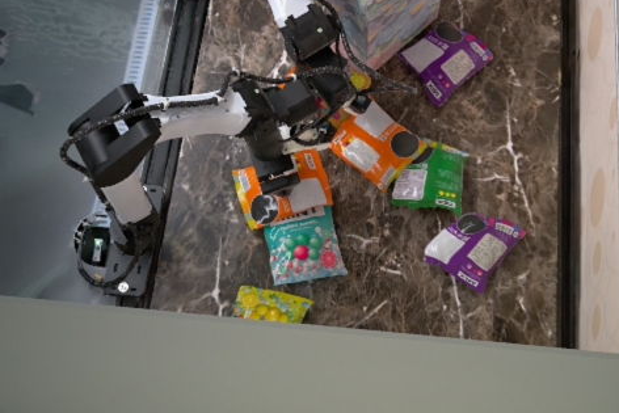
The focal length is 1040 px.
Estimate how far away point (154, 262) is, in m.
1.808
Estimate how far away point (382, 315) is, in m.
1.799
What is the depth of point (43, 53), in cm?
196.9
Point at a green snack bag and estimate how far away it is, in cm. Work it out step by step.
Pixel: (436, 178)
Edge pixels: (400, 170), (461, 181)
Span in the image = √((461 - 400)² + (181 - 170)²) = 62 px
Actual span ≈ 11.4 cm
Distance = focal length × actual span / span in the image = 1040 × 11.4 / 62 = 191.2 cm
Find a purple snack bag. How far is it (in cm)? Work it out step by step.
Pixel: (467, 253)
Edge pixels: (451, 274), (491, 217)
Span in the image = √((491 - 451)² + (274 - 217)²) = 70 px
Actual span ≈ 12.3 cm
Distance = focal length × actual span / span in the image = 1040 × 12.3 / 70 = 182.7 cm
